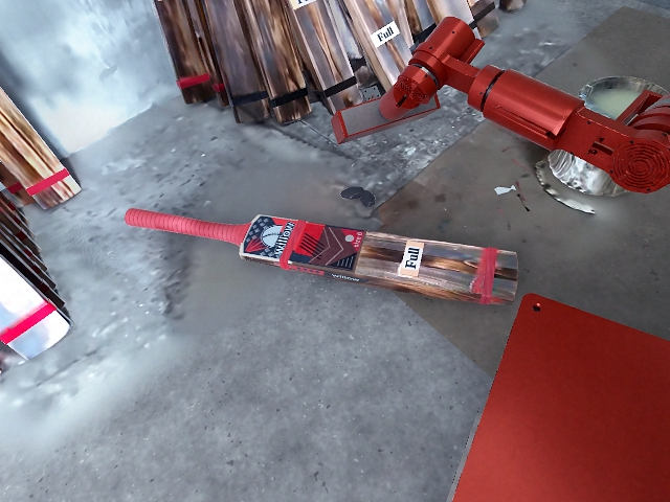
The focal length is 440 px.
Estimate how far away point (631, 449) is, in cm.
44.7
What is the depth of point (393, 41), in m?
1.149
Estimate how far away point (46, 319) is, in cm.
88.4
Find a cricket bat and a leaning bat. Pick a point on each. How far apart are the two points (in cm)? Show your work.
Cricket bat: at (357, 250), depth ≈ 89.1 cm
Leaning bat: at (14, 140), depth ≈ 103.5 cm
Offset across the image ≈ 84.1 cm
Depth offset = 103.5 − 89.1 = 14.4 cm
Straight-line distance = √(offset across the image² + depth offset²) = √(84.1² + 14.4²) = 85.3 cm
